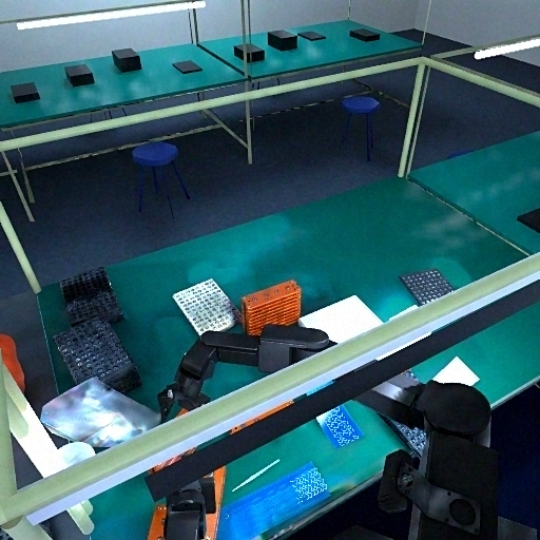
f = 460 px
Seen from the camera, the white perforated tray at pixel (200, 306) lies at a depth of 165.2cm.
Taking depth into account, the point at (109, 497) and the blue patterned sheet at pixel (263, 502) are 39.0cm apart.
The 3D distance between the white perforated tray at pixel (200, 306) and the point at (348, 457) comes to 73.1cm.
